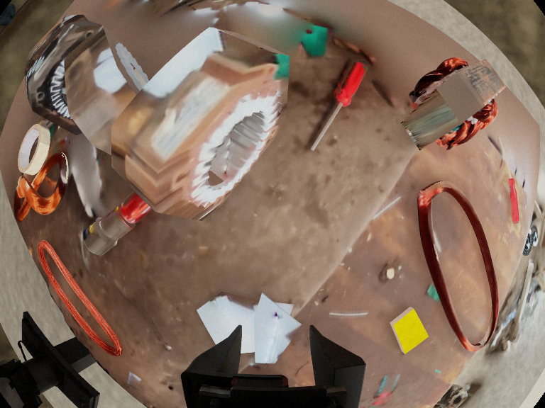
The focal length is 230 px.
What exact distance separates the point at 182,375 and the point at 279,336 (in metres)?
0.134

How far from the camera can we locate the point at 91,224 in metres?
0.203

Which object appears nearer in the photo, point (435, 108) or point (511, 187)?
point (435, 108)

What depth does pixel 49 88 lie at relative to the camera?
0.497 feet

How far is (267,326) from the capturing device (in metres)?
0.214

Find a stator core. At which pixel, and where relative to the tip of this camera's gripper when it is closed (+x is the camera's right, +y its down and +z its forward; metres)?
[214, 100], offset (-0.033, -0.175, -0.074)

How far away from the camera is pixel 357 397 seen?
4.01 inches

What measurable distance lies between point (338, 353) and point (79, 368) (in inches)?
20.24

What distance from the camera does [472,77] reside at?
0.437 feet

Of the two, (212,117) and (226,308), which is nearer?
(212,117)

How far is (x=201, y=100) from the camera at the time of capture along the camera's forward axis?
0.107m

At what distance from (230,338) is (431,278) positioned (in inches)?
9.18

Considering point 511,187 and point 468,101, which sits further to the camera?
point 511,187

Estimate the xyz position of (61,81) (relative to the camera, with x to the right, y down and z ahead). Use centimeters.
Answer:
(-25.2, -14.6, 16.0)

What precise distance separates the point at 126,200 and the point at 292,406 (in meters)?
0.235

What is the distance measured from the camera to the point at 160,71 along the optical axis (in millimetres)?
111

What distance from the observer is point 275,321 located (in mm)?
214

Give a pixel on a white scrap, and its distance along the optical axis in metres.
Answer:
(272,338), 0.212 metres

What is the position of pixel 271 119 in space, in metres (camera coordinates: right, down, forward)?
(-0.001, -0.072, 0.185)
